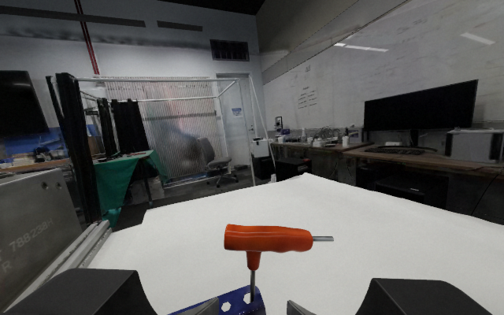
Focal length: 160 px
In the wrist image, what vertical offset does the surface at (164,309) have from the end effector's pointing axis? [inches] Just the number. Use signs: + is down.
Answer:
4.7
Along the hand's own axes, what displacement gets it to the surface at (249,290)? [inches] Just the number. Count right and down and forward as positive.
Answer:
-0.2, 0.9, 1.3
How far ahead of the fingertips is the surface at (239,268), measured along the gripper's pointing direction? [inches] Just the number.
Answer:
5.6
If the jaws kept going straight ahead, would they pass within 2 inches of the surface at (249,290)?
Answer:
Yes.
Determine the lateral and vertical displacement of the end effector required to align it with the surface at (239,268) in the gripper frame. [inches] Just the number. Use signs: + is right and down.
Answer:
-1.0, 4.1
